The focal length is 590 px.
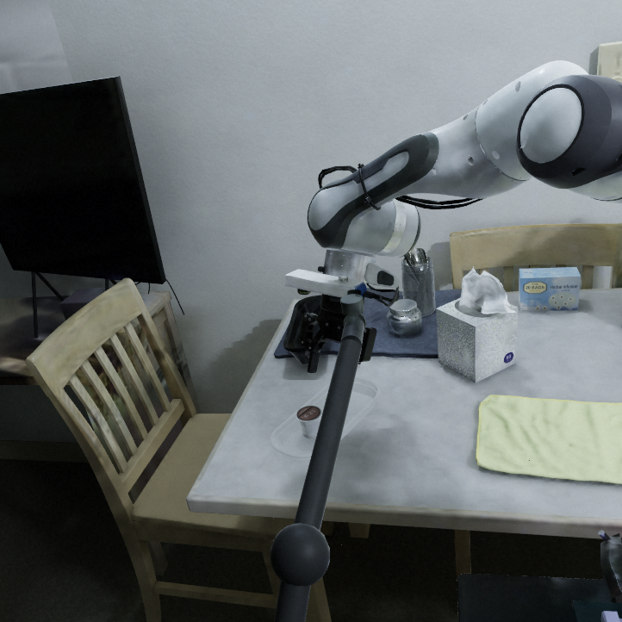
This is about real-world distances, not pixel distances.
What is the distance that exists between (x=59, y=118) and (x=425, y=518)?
1.236 meters

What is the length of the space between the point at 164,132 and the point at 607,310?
47.99 inches

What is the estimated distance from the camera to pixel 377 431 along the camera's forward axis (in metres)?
1.070

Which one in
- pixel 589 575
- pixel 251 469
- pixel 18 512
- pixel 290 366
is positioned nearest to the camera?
pixel 251 469

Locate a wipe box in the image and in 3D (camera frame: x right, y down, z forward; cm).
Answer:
[487,348], at (34.2, 7.3, 113.5)

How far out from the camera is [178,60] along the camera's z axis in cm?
152.5

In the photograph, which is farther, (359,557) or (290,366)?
(359,557)

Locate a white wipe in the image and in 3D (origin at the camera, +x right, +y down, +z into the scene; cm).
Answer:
(473, 287), at (32.0, -4.7, 115.5)

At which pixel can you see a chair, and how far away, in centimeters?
[119, 307], 152.1 centimeters

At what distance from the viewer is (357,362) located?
26.58 inches

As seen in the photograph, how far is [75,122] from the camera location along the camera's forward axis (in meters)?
1.427

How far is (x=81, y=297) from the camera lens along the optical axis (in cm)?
164.4

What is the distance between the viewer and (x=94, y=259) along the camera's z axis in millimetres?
1606

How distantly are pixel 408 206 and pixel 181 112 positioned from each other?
3.012ft

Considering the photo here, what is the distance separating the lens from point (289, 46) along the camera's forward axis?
1.451 meters

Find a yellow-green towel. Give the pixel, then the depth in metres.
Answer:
(546, 447), 0.957 metres

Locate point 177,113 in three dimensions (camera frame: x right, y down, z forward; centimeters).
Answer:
(-36.1, -53.3, 159.1)

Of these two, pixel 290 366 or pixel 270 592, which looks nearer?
pixel 290 366

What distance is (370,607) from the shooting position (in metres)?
1.583

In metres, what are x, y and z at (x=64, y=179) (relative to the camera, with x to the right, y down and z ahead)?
(-0.633, -0.337, 1.508)

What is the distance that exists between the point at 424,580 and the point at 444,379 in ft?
2.520

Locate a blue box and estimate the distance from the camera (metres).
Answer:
(538, 295), 1.362 metres
